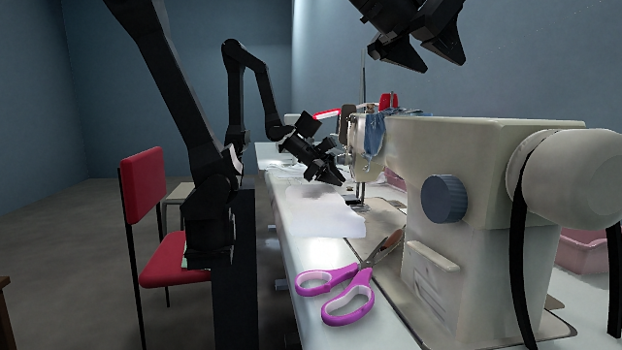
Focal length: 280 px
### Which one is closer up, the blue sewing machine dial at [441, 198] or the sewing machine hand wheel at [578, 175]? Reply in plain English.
The sewing machine hand wheel is in front.

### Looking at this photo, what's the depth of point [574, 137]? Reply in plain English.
It's about 202 mm away.

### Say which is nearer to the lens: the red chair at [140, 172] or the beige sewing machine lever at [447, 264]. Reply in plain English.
It's the beige sewing machine lever.

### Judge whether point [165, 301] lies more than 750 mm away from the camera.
Yes

